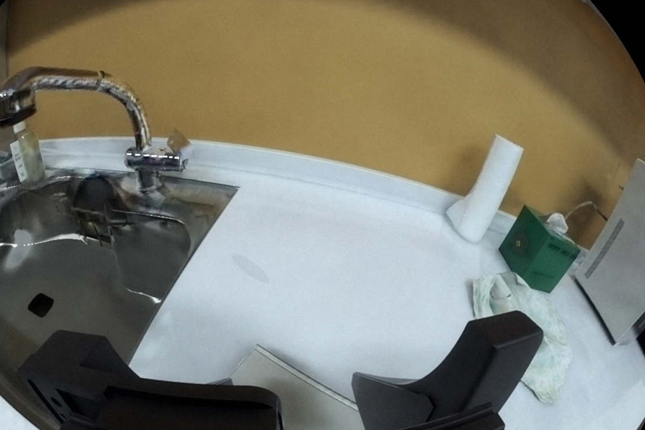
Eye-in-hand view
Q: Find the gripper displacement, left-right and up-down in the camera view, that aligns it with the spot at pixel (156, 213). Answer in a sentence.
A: You point straight at the spot at pixel (156, 213) after moving 8.6 inches left and 1.5 inches up.
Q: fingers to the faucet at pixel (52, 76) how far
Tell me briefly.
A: The faucet sits 16.7 inches from the gripper's fingertips.
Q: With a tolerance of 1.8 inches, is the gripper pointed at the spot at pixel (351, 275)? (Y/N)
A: N
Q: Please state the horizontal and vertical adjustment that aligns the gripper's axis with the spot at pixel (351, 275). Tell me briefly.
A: You'd move 3.2 inches right and 1.0 inches down.
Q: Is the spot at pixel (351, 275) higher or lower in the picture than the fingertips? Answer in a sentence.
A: The spot at pixel (351, 275) is higher in the picture.
